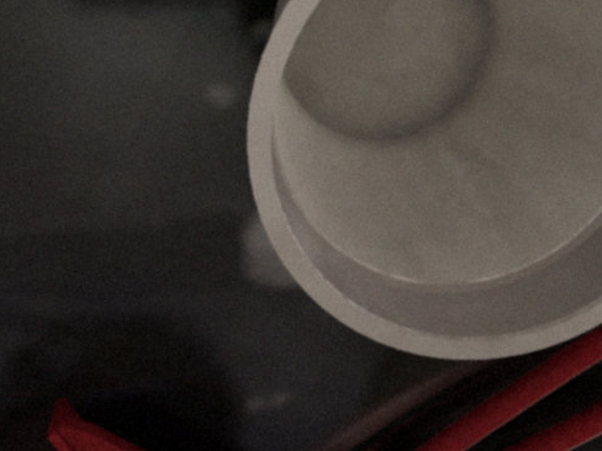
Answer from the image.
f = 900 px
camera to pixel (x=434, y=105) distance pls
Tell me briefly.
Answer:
22.3cm from the camera.
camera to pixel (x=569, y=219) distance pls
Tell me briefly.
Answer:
15.9cm from the camera.
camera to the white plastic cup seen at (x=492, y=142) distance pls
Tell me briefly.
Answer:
19.8cm from the camera.
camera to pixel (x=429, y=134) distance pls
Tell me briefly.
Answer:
22.1cm from the camera.
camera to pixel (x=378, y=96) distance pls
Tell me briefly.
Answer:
22.1cm from the camera.
